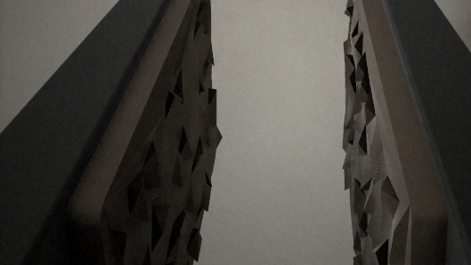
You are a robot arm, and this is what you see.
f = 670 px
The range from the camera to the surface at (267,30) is 216mm.
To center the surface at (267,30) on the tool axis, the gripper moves 8mm left and 47mm down.
